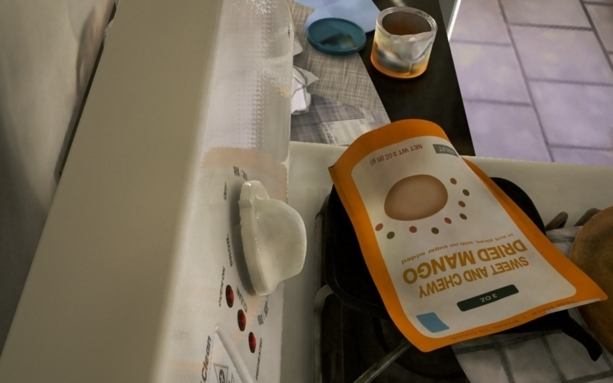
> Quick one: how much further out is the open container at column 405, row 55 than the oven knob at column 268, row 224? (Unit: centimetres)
69.9 cm
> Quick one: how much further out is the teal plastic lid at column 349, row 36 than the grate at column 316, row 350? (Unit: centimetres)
56.8 cm
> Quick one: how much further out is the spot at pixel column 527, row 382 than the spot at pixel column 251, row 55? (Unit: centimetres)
8.9 cm
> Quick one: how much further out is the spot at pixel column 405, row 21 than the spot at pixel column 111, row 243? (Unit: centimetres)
82.2 cm
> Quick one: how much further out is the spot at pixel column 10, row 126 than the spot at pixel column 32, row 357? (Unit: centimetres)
48.7 cm
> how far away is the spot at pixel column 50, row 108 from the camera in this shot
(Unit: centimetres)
86.9 cm
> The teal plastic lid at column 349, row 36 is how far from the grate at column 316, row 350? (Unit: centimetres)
66.5 cm
